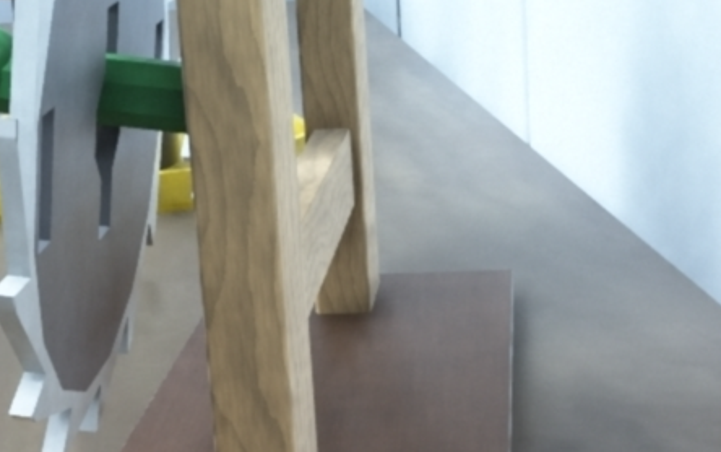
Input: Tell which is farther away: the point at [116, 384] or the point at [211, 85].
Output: Comparing the point at [211, 85] and the point at [116, 384], the more distant object is the point at [116, 384].
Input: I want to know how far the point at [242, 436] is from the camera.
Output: Looking through the camera, the point at [242, 436] is about 32.6 centimetres away.
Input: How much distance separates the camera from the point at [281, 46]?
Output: From the lens, the point at [281, 46] is about 32.8 centimetres away.
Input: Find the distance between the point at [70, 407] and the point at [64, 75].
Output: Straight-line distance, the point at [70, 407] to the point at [64, 75]: 6.8 centimetres.
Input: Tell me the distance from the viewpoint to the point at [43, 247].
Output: The point at [43, 247] sits 28.9 centimetres from the camera.
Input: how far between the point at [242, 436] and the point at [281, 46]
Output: The point at [242, 436] and the point at [281, 46] sit about 7.6 centimetres from each other.
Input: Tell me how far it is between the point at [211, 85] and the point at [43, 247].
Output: Measured in 3D, the distance from the point at [211, 85] to the point at [43, 247] is 4.5 centimetres.
